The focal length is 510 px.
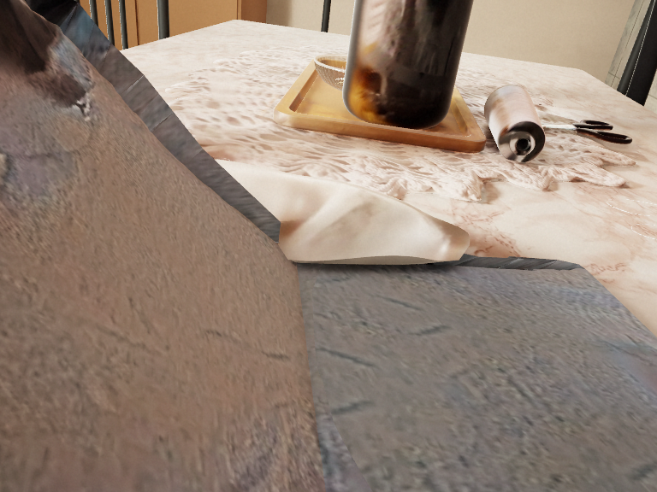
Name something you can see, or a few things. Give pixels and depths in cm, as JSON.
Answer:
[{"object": "black chair", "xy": [649, 47], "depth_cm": 96.0}, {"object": "pale pink thread spool", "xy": [517, 107], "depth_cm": 48.8}, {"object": "black handled scissors", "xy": [589, 125], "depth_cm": 61.5}]

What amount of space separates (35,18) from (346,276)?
0.173 meters

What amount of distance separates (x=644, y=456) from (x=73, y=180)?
210mm

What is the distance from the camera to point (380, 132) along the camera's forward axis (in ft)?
1.584

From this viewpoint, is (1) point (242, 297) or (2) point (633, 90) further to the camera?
(2) point (633, 90)

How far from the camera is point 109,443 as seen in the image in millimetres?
101

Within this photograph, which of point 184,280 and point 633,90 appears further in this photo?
point 633,90

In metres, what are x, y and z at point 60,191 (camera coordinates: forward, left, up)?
(0.137, 0.072, 0.015)

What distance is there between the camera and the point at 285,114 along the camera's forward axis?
1.592 feet

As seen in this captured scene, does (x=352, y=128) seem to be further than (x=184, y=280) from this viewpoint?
Yes

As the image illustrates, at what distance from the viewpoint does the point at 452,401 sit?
0.196 meters

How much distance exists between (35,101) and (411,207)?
0.195 meters

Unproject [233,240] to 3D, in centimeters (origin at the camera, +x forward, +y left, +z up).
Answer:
(21.9, 4.1, 0.2)

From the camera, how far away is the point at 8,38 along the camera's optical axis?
0.162 meters

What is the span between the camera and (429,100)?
489 millimetres

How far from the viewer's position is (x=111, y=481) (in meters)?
0.096

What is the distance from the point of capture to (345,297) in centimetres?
24.9

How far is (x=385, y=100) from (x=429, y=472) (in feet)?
1.259
